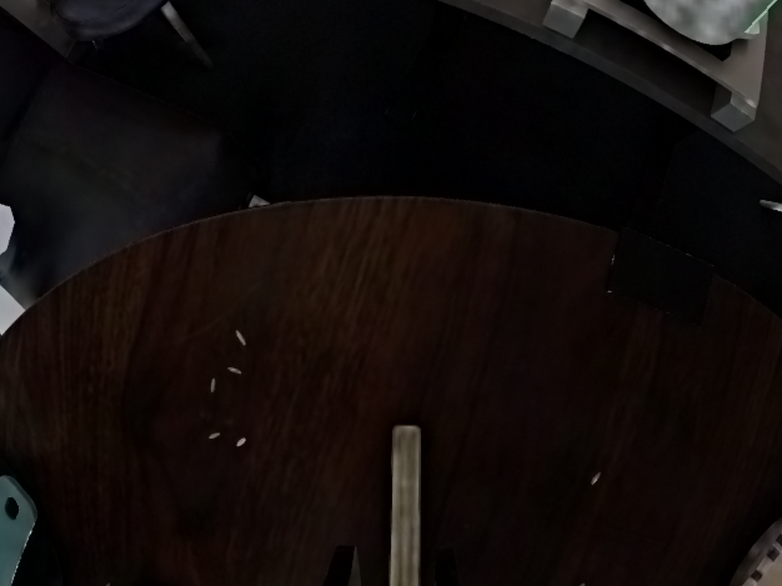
1. How far forward until the jaws are level with the spot at (482, 495)?
1: 3.9cm
2: 7.4cm
1
2. How far ahead, along the approach direction, is the spot at (542, 455) from the gripper fingers?
1: 3.9cm
2: 2.3cm
1
3. L/R offset to the spot at (316, 259) from the tips?
1: right by 3.3cm
2: left by 3.3cm
2
4. For pointing straight at the spot at (542, 455), is the needed shift up or down in the camera frame?
1: down
2: up
2
5. Should the hand be moved left or right to match up with the spot at (482, 495)?
1: right
2: left
1
6. I'm the arm. In my wrist camera, how far is the spot at (316, 259) above or below where I'm pointing?
1: down by 10.7cm
2: up by 10.7cm
2
7. Along the gripper's forward direction, how far do the fingertips have left to the spot at (316, 259)?
1: 2.4cm
2: 4.0cm
2
8. Lateral offset, tool tip to the spot at (542, 455)?
1: right by 5.7cm
2: left by 5.7cm
1
